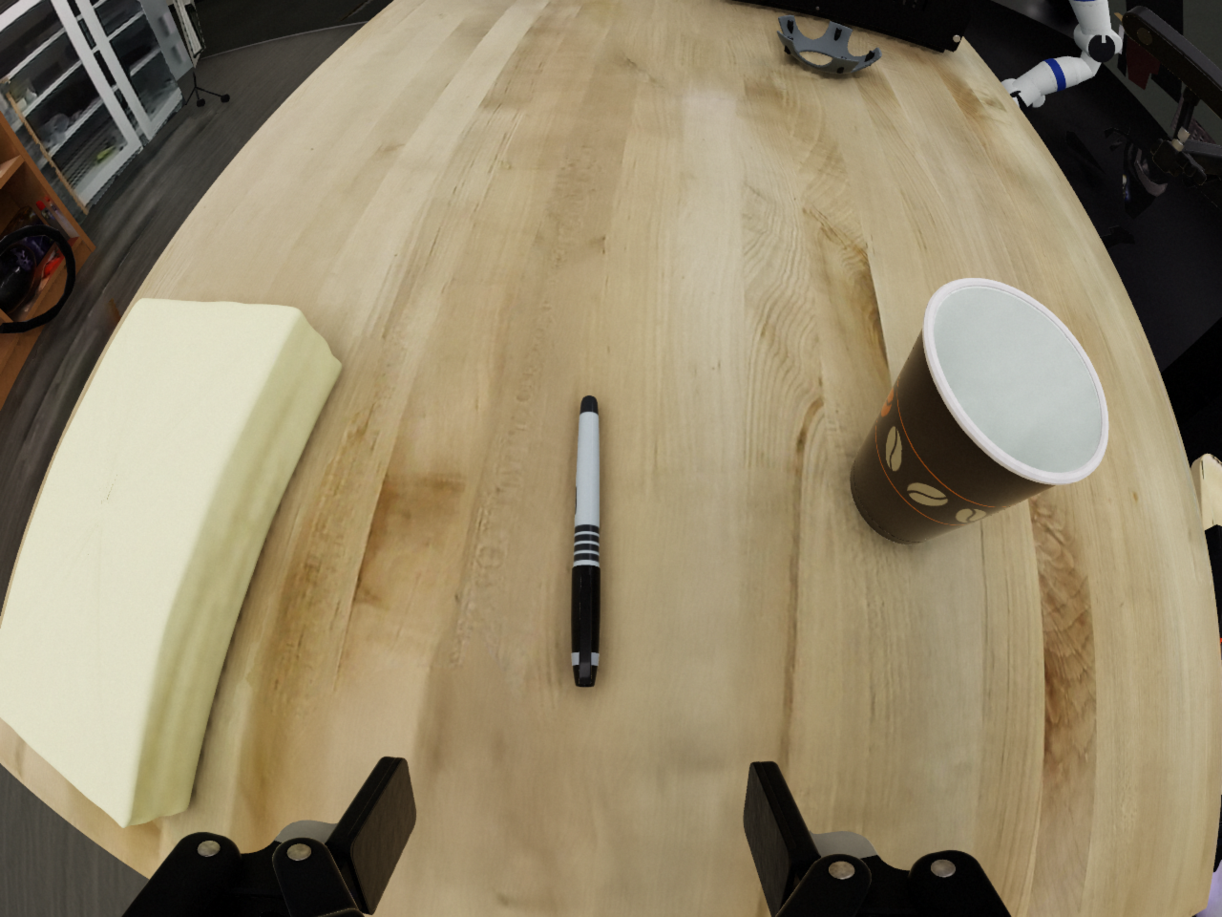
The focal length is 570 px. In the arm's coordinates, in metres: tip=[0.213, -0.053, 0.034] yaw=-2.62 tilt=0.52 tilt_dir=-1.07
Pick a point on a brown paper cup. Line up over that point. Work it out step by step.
Brown paper cup: at (982, 438)
Going straight down, the gripper lands at: (587, 751)
Gap right in the image ≈ 0.123 m
Gap up in the image ≈ 0.087 m
Image right, in the arm's axes = (cos(yaw), sin(yaw)) = (cos(-2.62), sin(-2.62)) = (-0.867, -0.498)
Image up, in the arm's axes = (-sin(yaw), cos(yaw)) = (0.498, -0.867)
Move = gap right · image right + gap up · image up = 0.123 · (-0.867, -0.498) + 0.087 · (0.498, -0.867) = (-0.063, -0.137) m
Target = tip + move = (0.213, -0.053) + (-0.063, -0.137) = (0.150, -0.190) m
Length of the move = √((-0.063)² + (-0.137)²) = 0.151 m
Lined up to begin with (within 0.02 m)? 0.151 ≥ 0.02, so no
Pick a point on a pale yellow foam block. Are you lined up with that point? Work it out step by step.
Pale yellow foam block: at (81, 626)
Going straight down, the gripper lands at: (587, 751)
Gap right in the image ≈ -0.227 m
Gap up in the image ≈ 0.022 m
Image right, in the arm's axes = (cos(yaw), sin(yaw)) = (cos(-2.62), sin(-2.62)) = (-0.867, -0.498)
Image up, in the arm's axes = (-sin(yaw), cos(yaw)) = (0.498, -0.867)
Move = gap right · image right + gap up · image up = -0.227 · (-0.867, -0.498) + 0.022 · (0.498, -0.867) = (0.208, 0.094) m
Target = tip + move = (0.213, -0.053) + (0.208, 0.094) = (0.421, 0.041) m
Length of the move = √(0.208² + 0.094²) = 0.228 m
Lined up (within 0.02 m)? 0.228 ≥ 0.02, so no
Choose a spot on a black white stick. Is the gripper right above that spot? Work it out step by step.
Black white stick: at (588, 467)
Going straight down, the gripper lands at: (587, 751)
Gap right in the image ≈ -0.001 m
Gap up in the image ≈ 0.122 m
Image right, in the arm's axes = (cos(yaw), sin(yaw)) = (cos(-2.62), sin(-2.62)) = (-0.867, -0.498)
Image up, in the arm's axes = (-sin(yaw), cos(yaw)) = (0.498, -0.867)
Move = gap right · image right + gap up · image up = -0.001 · (-0.867, -0.498) + 0.122 · (0.498, -0.867) = (0.062, -0.105) m
Target = tip + move = (0.213, -0.053) + (0.062, -0.105) = (0.275, -0.158) m
Length of the move = √(0.062² + (-0.105)²) = 0.122 m
Lined up (within 0.02 m)? 0.122 ≥ 0.02, so no
